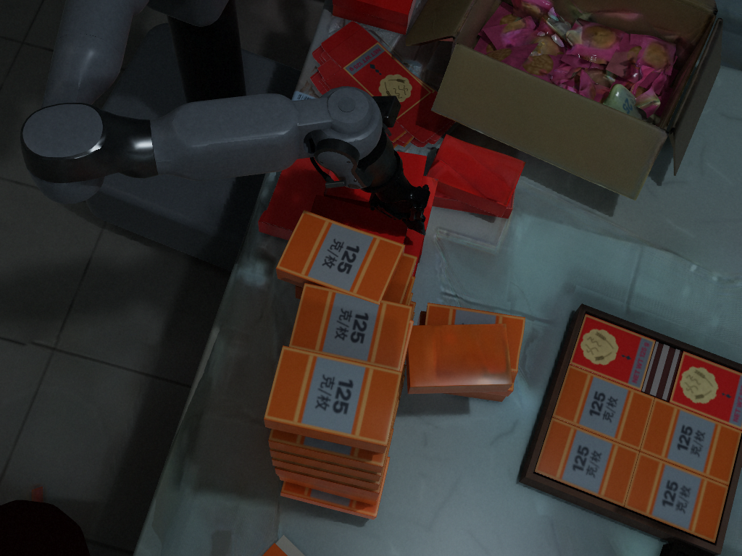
Figure out the length of the red box at (480,179).
1. 31 centimetres
2. 64 centimetres
3. 8 centimetres
4. 15 centimetres
Answer:
4
I'm about to grab the red box at (480,179). How wide is it?
1. 5 centimetres
2. 22 centimetres
3. 11 centimetres
4. 44 centimetres
Answer:
3
I'd like to know the distance between the dark tray at (588,499) and the red box at (480,179).
1. 39 centimetres
2. 58 centimetres
Answer:
2
length the orange box at (348,271) please
1. 11 centimetres
2. 22 centimetres
3. 16 centimetres
4. 31 centimetres
Answer:
3
From this vantage point, how far off is the orange box at (348,271)?
1. 233 centimetres
2. 44 centimetres
3. 134 centimetres
4. 77 centimetres
Answer:
3
